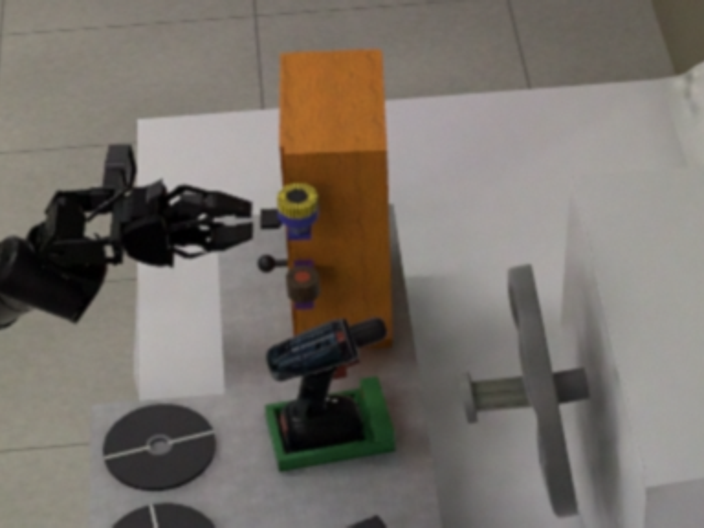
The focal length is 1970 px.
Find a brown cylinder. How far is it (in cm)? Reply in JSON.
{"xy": [299, 279], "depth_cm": 238.3}
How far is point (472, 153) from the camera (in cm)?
307.8
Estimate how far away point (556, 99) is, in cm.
316.9
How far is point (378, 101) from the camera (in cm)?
239.7
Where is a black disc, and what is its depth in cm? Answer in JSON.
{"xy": [160, 420], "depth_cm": 246.7}
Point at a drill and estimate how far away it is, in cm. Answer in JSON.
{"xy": [321, 411], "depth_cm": 240.0}
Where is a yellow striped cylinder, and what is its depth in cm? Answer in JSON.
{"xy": [303, 200], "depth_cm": 228.8}
